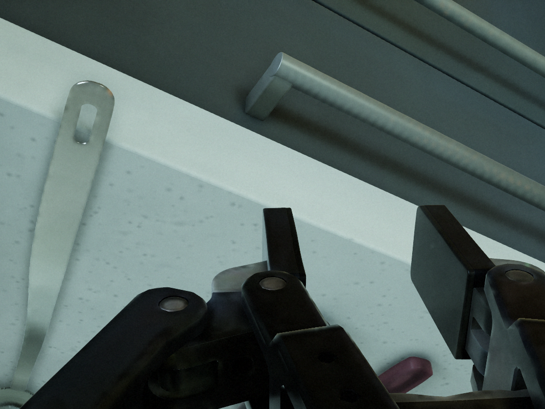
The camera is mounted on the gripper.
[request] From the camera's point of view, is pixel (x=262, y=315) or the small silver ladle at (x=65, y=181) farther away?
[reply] I'd go with the small silver ladle at (x=65, y=181).
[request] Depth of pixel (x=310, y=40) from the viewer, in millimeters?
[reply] Estimated at 405mm.
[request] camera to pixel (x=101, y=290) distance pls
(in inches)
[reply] I'd estimate 12.8in.
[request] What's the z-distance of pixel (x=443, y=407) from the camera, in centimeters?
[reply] Approximately 9.7cm.
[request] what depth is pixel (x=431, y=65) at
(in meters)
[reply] Looks like 0.479m.
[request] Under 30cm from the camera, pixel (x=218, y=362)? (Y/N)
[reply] Y
